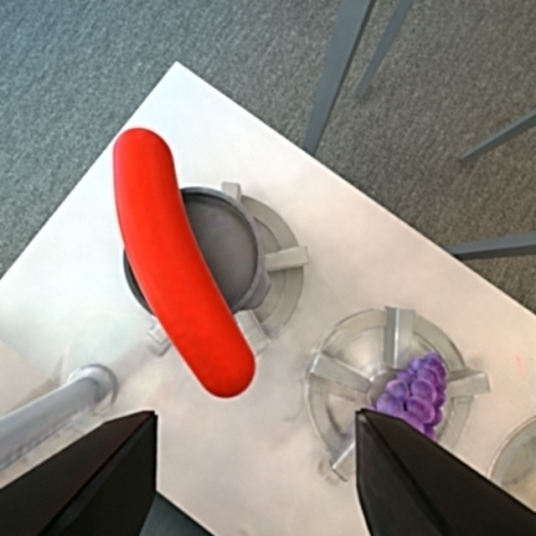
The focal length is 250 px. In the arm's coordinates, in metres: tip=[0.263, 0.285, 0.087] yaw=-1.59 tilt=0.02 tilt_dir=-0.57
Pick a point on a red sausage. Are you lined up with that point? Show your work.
Red sausage: pixel (163, 239)
Spot straight below the gripper: (261, 345)
Gap right in the picture ≈ -0.032 m
Gap up in the picture ≈ 0.060 m
Picture right, in the arm's axes = (cos(yaw), sin(yaw)) = (cos(-1.59), sin(-1.59)) = (-0.019, -1.000)
Picture up, in the arm's axes = (-sin(yaw), cos(yaw)) = (1.000, -0.019)
Move = gap right * picture right + gap up * picture up = -0.032 * (-0.019, -1.000) + 0.060 * (1.000, -0.019) = (0.061, 0.031) m
Goal = tip + move = (0.263, 0.285) + (0.061, 0.031) = (0.324, 0.316) m
Length of the move = sqrt(0.061^2 + 0.031^2) = 0.068 m
Lined up (within 0.02 m)? 0.068 >= 0.02, so no
